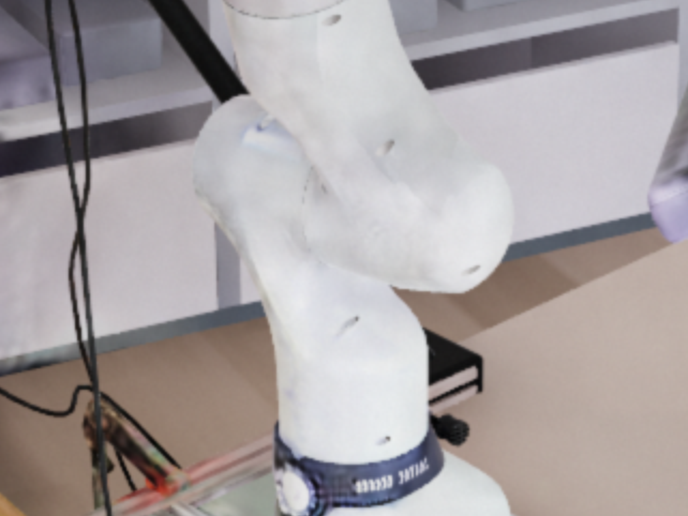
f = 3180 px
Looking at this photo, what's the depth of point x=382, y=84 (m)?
2.16 meters.
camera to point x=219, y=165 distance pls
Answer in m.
2.27 meters.
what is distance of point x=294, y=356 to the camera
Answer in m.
2.29 meters.
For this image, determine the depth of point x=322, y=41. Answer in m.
2.12 meters.
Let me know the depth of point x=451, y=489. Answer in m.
2.37 meters.
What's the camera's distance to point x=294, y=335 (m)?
2.28 meters.
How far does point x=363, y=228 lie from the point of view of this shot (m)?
2.19 meters.
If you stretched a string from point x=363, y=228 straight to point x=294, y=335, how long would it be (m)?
0.13 meters.
